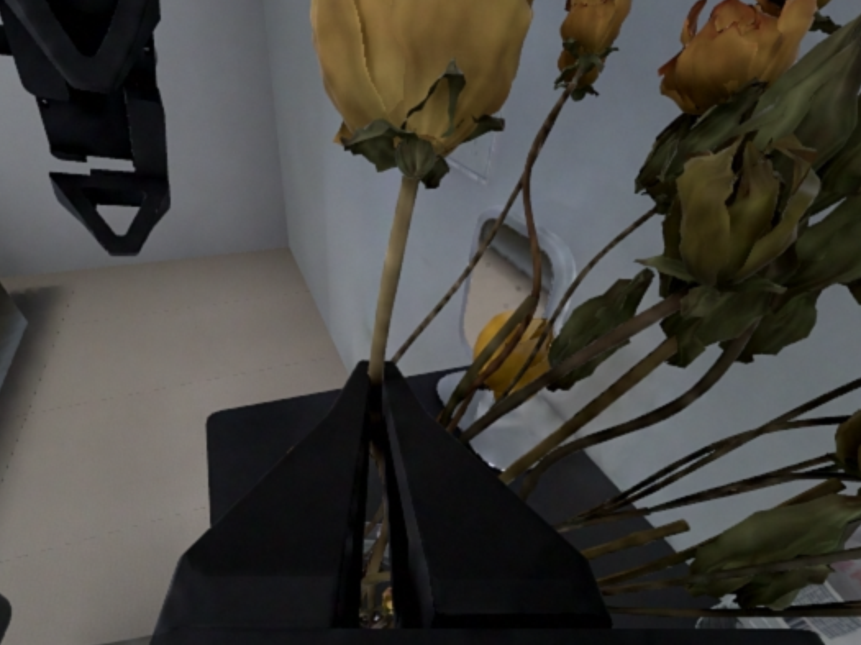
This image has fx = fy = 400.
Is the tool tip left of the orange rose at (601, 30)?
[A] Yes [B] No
A
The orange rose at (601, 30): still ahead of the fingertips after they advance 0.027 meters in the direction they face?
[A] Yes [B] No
A
